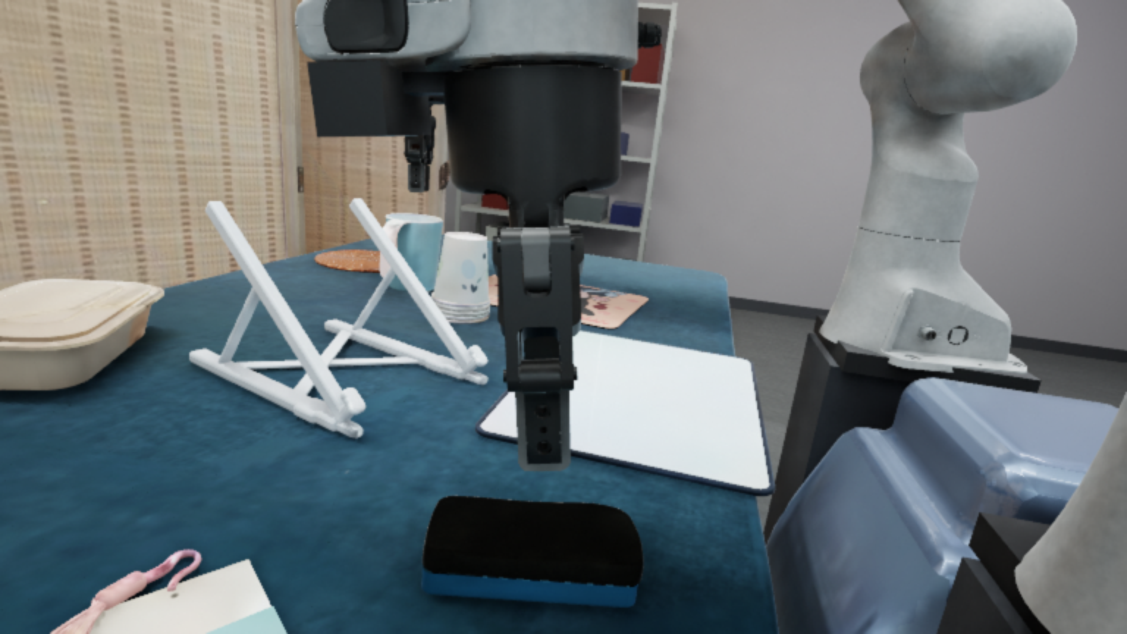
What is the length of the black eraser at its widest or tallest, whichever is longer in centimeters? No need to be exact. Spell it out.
Eleven centimetres

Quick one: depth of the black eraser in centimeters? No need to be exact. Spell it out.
Thirty centimetres

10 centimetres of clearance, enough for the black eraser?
Yes

